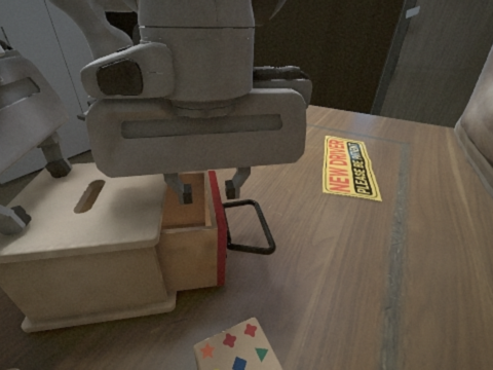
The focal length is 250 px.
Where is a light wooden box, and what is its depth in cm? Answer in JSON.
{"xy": [106, 245], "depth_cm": 20.1}
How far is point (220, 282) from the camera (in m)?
0.28
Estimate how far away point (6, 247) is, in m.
0.20
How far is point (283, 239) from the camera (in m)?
0.36
